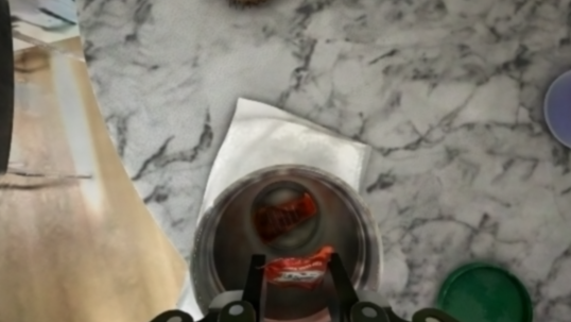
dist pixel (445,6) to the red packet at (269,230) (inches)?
11.4 inches or so.
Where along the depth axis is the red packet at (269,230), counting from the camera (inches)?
9.5 inches.
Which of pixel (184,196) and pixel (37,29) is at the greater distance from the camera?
It would be pixel (37,29).
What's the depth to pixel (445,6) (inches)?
Around 10.4 inches.
